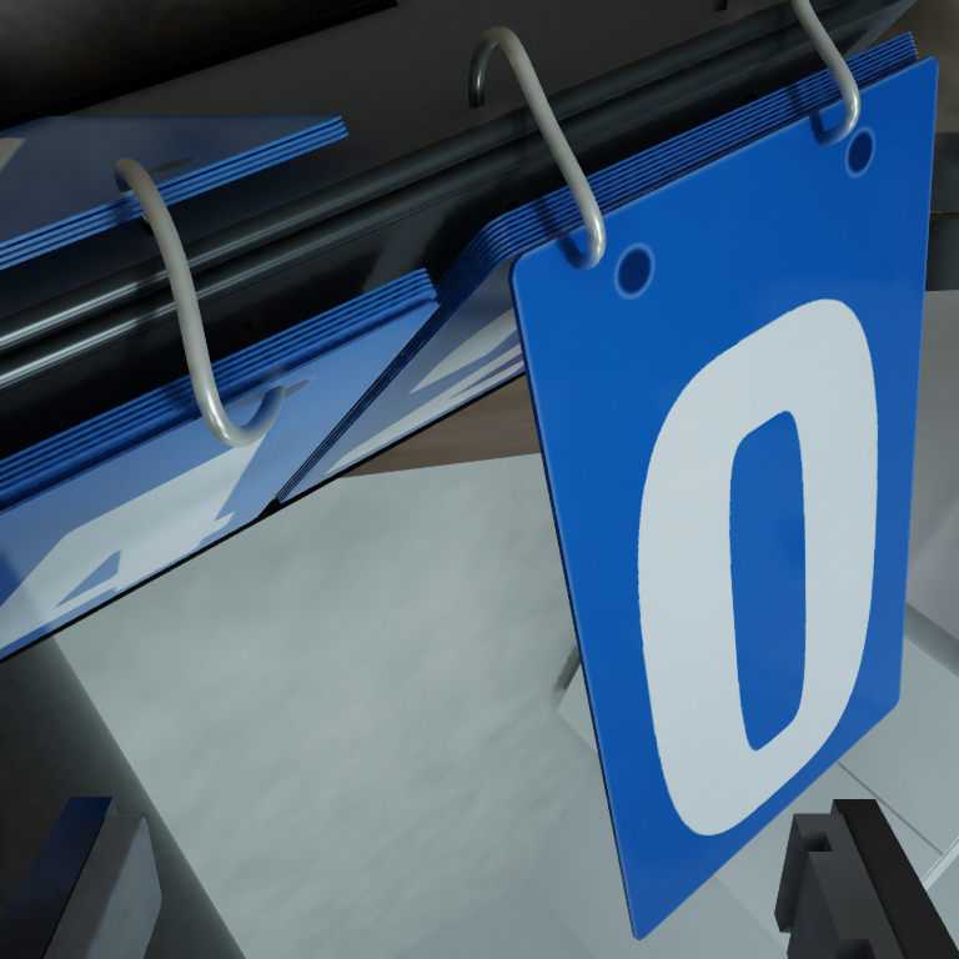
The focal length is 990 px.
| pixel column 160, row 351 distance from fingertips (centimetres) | 5.9 |
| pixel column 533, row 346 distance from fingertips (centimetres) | 5.8 |
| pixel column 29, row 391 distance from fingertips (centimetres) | 5.9 |
